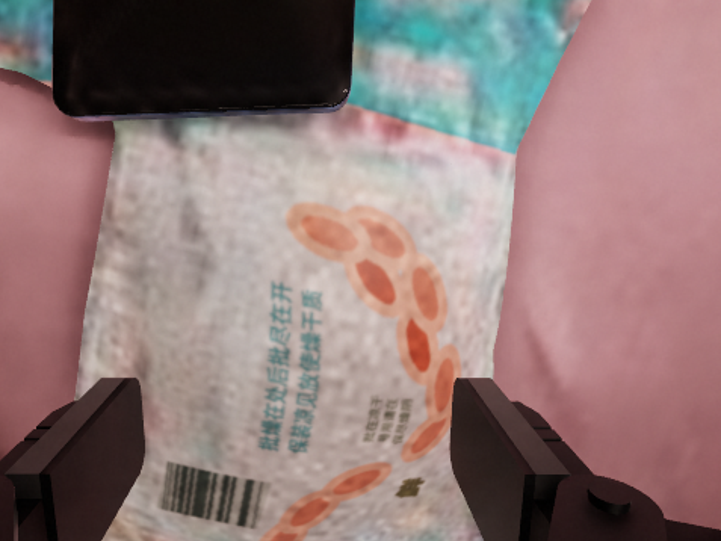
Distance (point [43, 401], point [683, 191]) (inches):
8.6
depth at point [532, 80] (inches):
5.9
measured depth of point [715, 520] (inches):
7.8
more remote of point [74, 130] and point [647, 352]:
point [647, 352]
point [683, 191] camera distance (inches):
6.7
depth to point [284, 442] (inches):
5.7
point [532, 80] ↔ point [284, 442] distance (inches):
4.9
